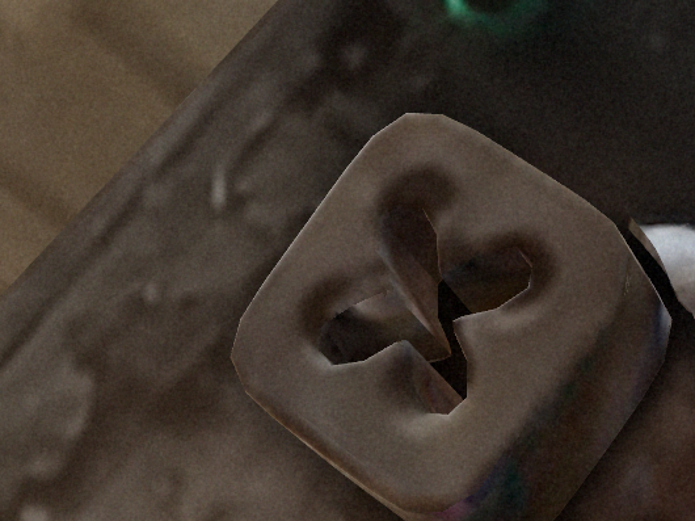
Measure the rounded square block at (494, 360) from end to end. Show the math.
Real span: about 5.0 cm
Opposite edges: (306, 223), (610, 444)
Apparent span = sqrt((610 - 306)^2 + (444 - 223)^2) = 376 px
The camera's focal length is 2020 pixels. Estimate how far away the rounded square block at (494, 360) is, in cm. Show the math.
Depth = focal length * real span / apparent span = 2020 * 5.0 / 376 = 26.9 cm
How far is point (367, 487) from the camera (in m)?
0.26
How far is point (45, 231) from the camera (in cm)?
99.9
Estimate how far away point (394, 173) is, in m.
0.27
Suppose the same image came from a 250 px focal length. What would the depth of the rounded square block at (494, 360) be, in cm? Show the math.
Depth = focal length * real span / apparent span = 250 * 5.0 / 376 = 3.3 cm
